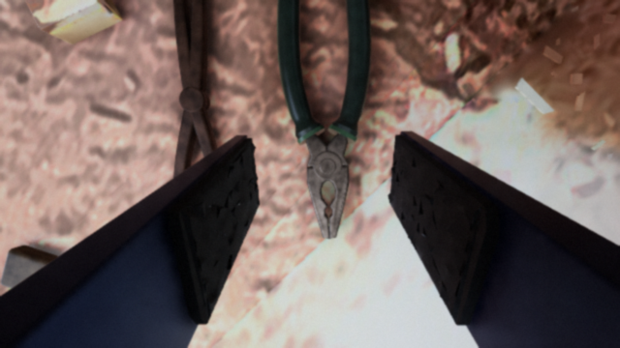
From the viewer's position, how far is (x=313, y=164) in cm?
15.5

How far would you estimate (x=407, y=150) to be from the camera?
0.074 m

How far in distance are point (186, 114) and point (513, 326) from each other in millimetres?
173

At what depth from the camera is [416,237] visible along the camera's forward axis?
0.069m

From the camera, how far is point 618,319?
24mm

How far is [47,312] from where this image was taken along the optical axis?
0.024m

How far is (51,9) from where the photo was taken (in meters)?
0.150

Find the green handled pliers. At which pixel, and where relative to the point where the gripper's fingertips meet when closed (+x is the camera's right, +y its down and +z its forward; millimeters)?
(355, 98), offset (21, -43, 59)

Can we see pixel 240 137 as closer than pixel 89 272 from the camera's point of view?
No

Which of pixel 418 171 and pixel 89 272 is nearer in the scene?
pixel 89 272

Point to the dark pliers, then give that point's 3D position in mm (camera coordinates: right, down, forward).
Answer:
[198, 123], at (-69, -31, 162)

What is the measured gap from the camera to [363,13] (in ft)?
0.491

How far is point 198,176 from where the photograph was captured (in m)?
0.054

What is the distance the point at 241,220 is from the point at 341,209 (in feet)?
0.300

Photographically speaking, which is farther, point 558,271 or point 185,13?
point 185,13

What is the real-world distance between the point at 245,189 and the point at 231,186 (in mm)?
12

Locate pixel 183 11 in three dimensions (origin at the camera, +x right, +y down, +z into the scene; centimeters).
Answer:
(-7.6, -9.9, 15.9)

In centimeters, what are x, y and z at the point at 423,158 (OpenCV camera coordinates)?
(2.7, -0.4, 6.3)

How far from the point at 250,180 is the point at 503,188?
6.5 centimetres
